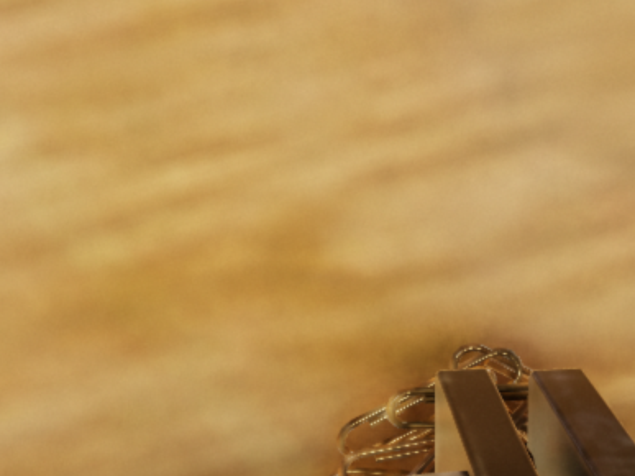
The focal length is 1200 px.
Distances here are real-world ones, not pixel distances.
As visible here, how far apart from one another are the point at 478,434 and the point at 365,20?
0.056 metres

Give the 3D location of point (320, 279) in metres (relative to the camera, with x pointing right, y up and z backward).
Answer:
(0.000, -0.006, -0.169)

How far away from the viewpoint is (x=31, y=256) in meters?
0.154

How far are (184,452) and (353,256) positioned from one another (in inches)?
1.44

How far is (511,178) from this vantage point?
0.571 ft

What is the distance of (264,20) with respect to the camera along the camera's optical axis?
0.155 metres

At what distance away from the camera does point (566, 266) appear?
0.182 metres

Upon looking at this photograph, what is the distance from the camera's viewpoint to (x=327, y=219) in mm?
166

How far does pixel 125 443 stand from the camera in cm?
16.6

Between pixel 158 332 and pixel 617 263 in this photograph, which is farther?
pixel 617 263

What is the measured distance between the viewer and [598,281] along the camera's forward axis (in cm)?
18.4

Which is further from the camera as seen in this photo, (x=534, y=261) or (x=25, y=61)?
(x=534, y=261)

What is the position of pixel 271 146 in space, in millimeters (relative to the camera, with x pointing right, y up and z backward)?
(-6, 12, -160)

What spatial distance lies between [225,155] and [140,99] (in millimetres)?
14

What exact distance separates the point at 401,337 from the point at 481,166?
27 millimetres

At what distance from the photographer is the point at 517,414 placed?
0.174 metres

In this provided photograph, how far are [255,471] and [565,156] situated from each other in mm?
64

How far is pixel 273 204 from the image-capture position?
163 mm

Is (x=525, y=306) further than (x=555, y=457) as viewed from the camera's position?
Yes

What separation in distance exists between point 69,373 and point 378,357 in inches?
1.77

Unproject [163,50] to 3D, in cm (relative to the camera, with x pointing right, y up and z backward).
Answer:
(-2.0, 2.4, -15.2)
